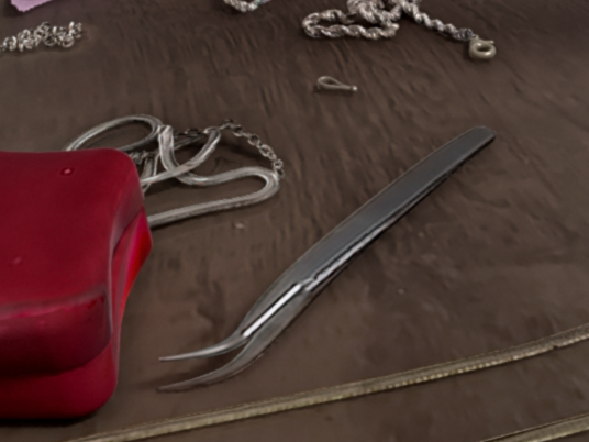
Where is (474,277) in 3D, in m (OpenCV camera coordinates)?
(0.039, 0.012, 0.198)

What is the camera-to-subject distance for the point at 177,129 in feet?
0.843

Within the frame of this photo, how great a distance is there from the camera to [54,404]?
16.5cm

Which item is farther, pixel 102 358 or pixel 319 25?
pixel 319 25

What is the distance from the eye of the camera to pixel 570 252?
20.2cm

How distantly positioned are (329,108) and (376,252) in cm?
6.8

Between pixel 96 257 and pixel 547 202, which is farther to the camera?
pixel 547 202

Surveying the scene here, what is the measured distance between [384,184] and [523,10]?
0.110 meters

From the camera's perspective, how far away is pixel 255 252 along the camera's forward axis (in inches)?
8.24

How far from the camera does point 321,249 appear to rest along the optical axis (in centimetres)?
19.9

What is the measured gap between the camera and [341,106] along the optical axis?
0.261 meters

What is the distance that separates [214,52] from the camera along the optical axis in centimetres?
29.5

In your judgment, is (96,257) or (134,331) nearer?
(96,257)

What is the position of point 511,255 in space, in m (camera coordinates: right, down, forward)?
(0.048, 0.008, 0.203)

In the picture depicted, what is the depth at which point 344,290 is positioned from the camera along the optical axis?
19.7cm

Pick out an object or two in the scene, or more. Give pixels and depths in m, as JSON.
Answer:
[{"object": "silver flat chain", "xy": [266, 174], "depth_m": 0.232}, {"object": "red velvet box", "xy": [4, 289], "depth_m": 0.156}, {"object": "curved silver tweezers", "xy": [265, 315], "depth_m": 0.181}]

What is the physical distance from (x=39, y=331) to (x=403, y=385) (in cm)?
7.0

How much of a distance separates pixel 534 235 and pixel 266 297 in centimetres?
6.6
